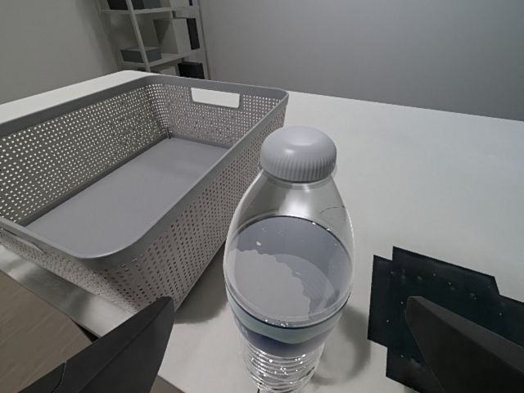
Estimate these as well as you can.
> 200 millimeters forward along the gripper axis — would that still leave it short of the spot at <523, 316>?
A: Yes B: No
B
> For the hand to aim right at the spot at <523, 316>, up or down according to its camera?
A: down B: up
A
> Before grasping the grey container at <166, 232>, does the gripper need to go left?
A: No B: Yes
B
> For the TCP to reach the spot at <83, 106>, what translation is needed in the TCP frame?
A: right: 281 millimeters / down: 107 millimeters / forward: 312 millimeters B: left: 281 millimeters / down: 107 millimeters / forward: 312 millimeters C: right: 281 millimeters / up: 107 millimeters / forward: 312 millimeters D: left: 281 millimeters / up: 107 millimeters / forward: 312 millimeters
D
